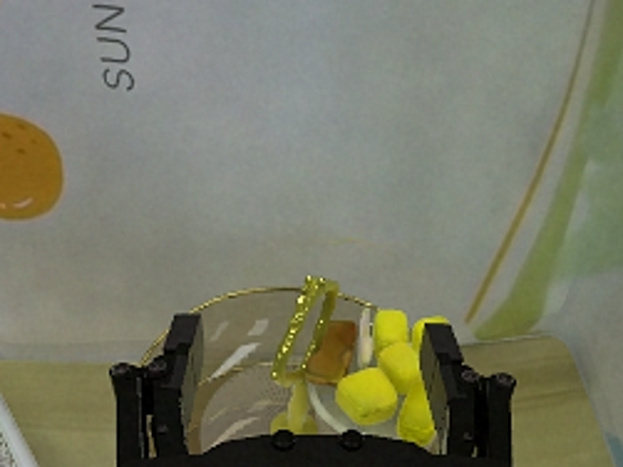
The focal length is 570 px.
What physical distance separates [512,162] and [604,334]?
24.9 centimetres

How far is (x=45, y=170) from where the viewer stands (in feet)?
1.21

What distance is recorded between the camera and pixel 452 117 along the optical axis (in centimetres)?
35.9

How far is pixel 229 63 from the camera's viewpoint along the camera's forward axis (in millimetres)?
338

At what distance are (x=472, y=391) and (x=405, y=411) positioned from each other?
0.07 metres

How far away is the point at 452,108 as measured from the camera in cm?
35.3

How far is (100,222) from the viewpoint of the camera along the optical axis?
1.340 feet

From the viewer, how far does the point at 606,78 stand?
370mm

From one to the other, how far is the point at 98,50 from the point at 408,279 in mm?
316

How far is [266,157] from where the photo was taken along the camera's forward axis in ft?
1.29

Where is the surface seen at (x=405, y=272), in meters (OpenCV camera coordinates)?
(0.081, 0.033, 0.489)

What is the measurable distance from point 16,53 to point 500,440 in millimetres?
324

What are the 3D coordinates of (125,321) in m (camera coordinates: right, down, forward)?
(-0.187, 0.090, 0.554)

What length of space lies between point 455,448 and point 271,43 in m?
0.27

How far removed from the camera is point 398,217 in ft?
1.42

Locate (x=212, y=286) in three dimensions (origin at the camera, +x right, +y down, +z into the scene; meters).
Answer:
(-0.088, 0.047, 0.501)

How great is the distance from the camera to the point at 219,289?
1.654ft

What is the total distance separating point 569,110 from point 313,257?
9.13 inches
